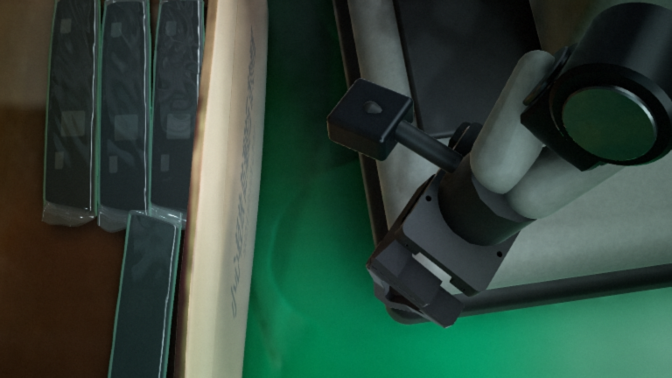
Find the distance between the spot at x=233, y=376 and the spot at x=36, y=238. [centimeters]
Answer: 30.0 centimeters
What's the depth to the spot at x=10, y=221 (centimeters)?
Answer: 103.5 centimeters
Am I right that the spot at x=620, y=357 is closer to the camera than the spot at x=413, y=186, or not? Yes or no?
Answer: no
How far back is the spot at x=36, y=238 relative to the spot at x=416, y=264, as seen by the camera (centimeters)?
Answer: 43.6 centimeters
